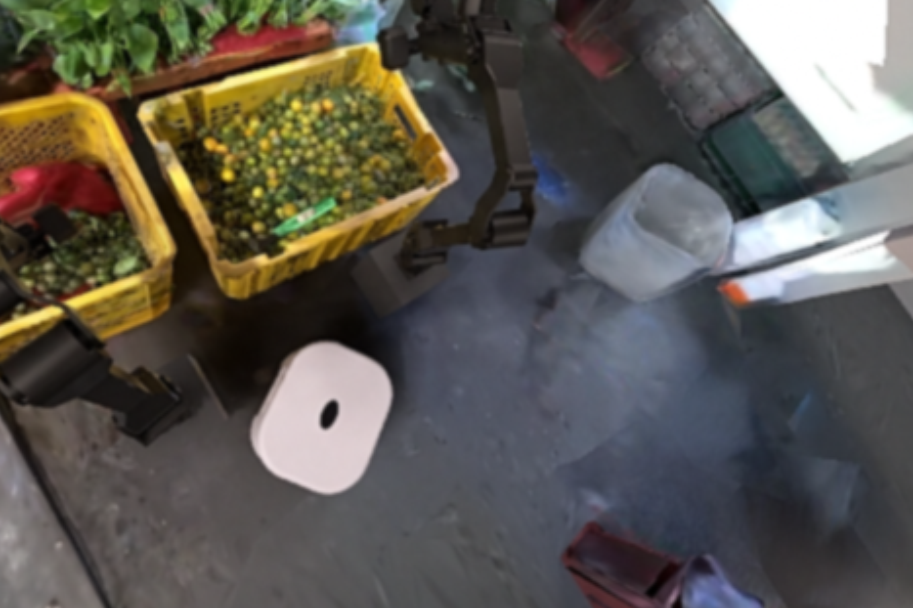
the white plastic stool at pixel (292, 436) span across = 249 mm
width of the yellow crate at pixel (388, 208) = 529 mm
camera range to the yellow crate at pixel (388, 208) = 919 mm
